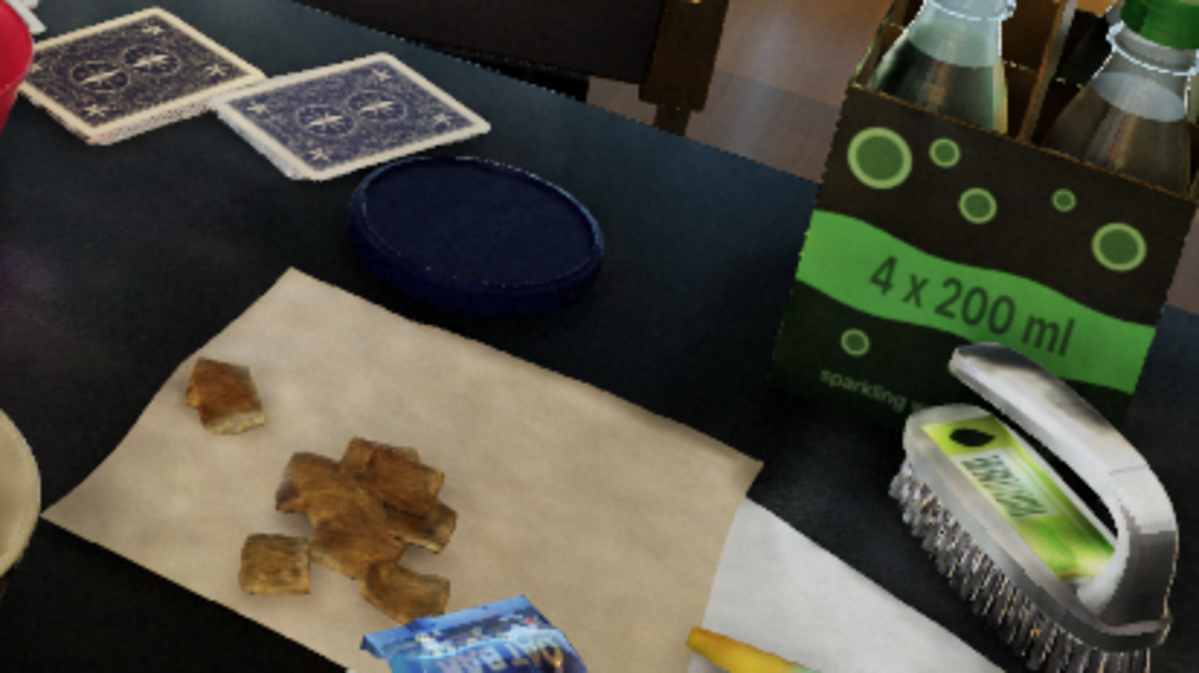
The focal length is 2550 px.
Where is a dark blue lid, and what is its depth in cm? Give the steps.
Location: (489, 230)
Edges: (348, 211), (600, 262)
Span in pixels = sqrt((600 - 348)^2 + (262 - 211)^2) = 257 px
True span: about 8.8 cm
Depth = focal length * true span / span in pixels = 2550 * 8.8 / 257 = 87.3 cm
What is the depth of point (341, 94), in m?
0.96
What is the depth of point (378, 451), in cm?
76.1
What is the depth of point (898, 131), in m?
0.79
